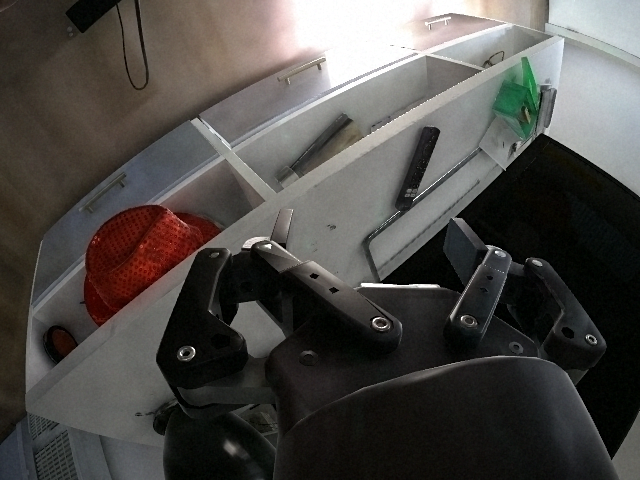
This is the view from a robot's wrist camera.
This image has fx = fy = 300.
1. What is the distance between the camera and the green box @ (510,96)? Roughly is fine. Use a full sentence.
Seen from the camera, the green box @ (510,96) lies at a depth of 20 inches.
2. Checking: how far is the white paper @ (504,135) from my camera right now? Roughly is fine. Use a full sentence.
Relative to the camera, the white paper @ (504,135) sits at a depth of 24 inches.
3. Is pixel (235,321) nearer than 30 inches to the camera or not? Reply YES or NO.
YES.
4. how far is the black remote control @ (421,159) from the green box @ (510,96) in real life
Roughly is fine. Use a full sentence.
distance from the green box @ (510,96) to the black remote control @ (421,159) is roughly 12 inches
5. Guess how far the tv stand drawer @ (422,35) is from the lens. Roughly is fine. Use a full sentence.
Along the camera's viewing axis, the tv stand drawer @ (422,35) is 28 inches out.
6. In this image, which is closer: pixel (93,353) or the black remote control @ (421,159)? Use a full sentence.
Between pixel (93,353) and the black remote control @ (421,159), the lens is nearest to pixel (93,353).
